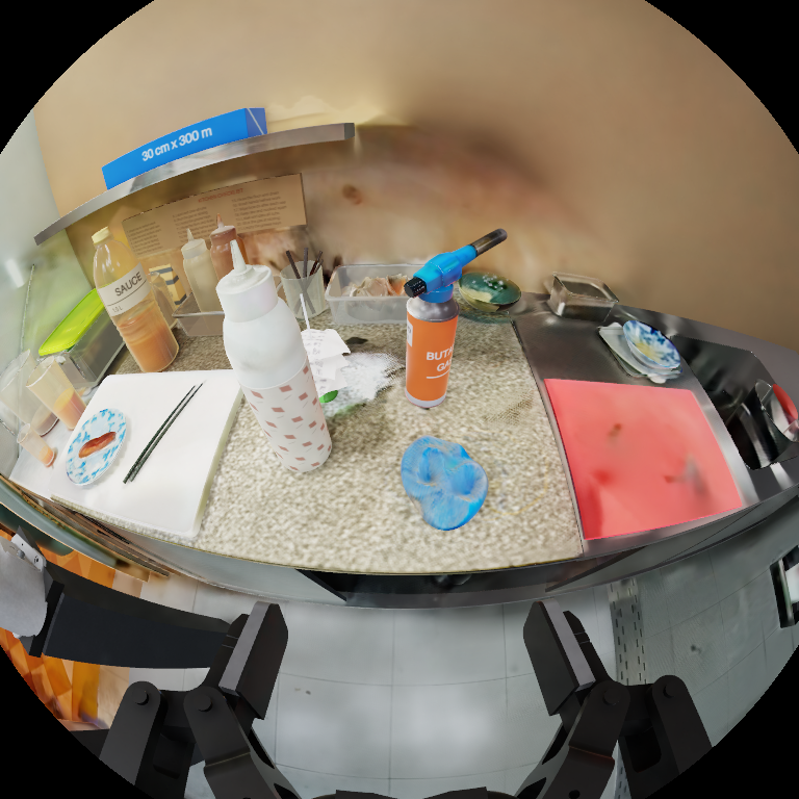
Operator: alignment move for the orange butane torch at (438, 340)?
A: 4.5 centimetres to the right / 7.3 centimetres down
B: 4.5 centimetres to the right / 7.3 centimetres up
C: 4.5 centimetres to the left / 7.3 centimetres up
D: 4.5 centimetres to the left / 7.3 centimetres down
Robot: B
Operator: How far is the white cutting board at (189, 449) from the end effector fingertips?
A: 44.1 centimetres
B: 20.9 centimetres
Robot: A
Operator: How far left/right must the TCP travel to sit in line with the point at (229, 302)?
A: 13.9 centimetres to the left
B: 13.9 centimetres to the right
Robot: A
